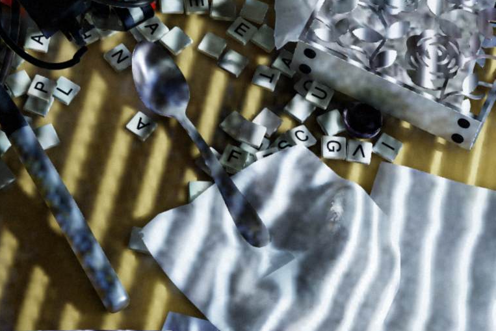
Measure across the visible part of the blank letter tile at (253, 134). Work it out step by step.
True size ≈ 1.9 cm
Opposite edges: (239, 129), (263, 138)
Size in the image = √((263 − 239)² + (138 − 129)²) = 26 px
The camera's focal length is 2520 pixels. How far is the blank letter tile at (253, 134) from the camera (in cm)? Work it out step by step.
Depth = focal length × true size ÷ size in the image = 2520 × 1.9 ÷ 26 = 184.2 cm
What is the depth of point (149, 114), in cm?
194.9
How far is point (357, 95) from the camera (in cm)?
196.3
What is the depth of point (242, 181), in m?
1.92
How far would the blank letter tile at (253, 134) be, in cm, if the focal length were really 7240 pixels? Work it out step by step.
Depth = focal length × true size ÷ size in the image = 7240 × 1.9 ÷ 26 = 529.1 cm
